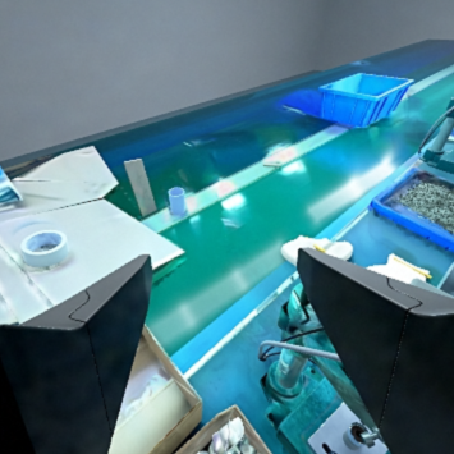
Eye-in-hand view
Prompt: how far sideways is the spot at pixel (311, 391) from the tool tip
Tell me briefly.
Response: 162 mm to the right or so.

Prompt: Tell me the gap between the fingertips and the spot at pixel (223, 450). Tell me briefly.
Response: roughly 349 mm

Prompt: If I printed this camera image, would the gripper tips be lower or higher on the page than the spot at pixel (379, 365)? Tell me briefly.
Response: In the camera image, the gripper tips appear higher than the spot at pixel (379, 365).

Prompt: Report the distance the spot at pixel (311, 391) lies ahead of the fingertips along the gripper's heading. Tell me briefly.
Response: 199 mm or so.

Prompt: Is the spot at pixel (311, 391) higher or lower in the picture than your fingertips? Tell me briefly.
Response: In the picture, the spot at pixel (311, 391) appears lower than the fingertips.

